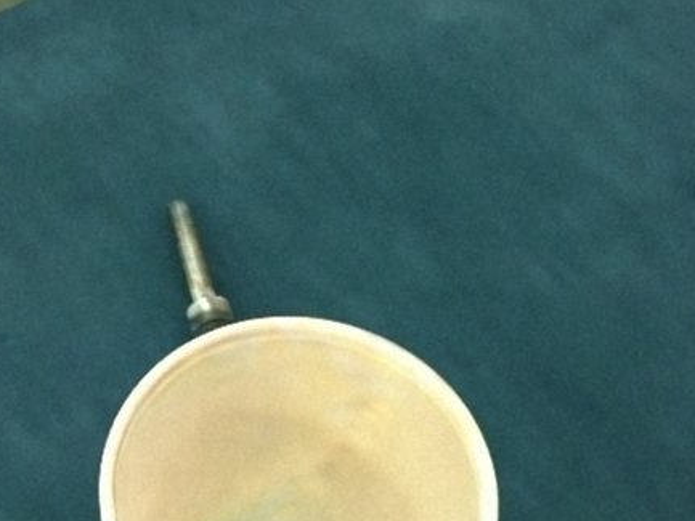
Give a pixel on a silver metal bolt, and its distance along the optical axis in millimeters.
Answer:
(212, 310), 444 millimeters

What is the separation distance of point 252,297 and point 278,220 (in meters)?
0.030

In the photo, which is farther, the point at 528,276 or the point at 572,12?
the point at 572,12

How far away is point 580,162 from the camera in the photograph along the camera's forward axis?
50.5 centimetres

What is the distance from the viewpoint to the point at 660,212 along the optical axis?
49.7cm

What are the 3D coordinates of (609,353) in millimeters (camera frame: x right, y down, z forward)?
(76, 27, 466)

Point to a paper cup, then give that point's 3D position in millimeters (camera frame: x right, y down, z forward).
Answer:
(228, 460), at (-26, 44, 343)

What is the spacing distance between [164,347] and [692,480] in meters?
0.153

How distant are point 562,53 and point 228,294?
14.9 centimetres

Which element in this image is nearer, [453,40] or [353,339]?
[353,339]

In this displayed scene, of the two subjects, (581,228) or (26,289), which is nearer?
(26,289)

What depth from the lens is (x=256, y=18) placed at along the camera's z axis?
52.6 cm

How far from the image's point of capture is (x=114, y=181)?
0.481m

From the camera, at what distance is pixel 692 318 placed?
0.476 m

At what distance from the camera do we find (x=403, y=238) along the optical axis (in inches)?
18.94

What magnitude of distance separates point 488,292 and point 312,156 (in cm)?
7.2

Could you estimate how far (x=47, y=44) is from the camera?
1.673 feet

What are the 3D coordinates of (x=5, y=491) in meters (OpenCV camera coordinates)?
(-0.093, 0.063, 0.418)

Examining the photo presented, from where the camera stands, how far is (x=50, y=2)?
1.708ft
